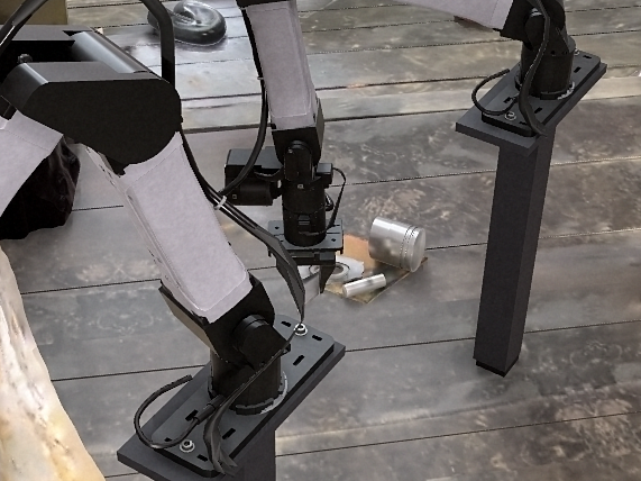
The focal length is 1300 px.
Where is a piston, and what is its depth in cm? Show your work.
Location: (386, 238)
Edge pixels: (369, 235), (424, 252)
Size in the image = √((424 - 369)² + (252 - 235)²) = 58 px
Physical size ≈ 8.9 cm
Depth = focal length · physical size / size in the image = 1300 · 8.9 / 58 = 199.5 cm
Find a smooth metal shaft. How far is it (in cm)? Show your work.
Location: (365, 283)
Edge pixels: (342, 292), (384, 279)
Size in the image = √((384 - 342)² + (292 - 279)²) = 44 px
Physical size ≈ 6.8 cm
Depth = focal length · physical size / size in the image = 1300 · 6.8 / 44 = 200.9 cm
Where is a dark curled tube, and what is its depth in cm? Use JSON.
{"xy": [199, 26], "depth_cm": 284.7}
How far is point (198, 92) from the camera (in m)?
2.74
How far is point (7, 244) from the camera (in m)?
2.06
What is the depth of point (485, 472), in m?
1.71
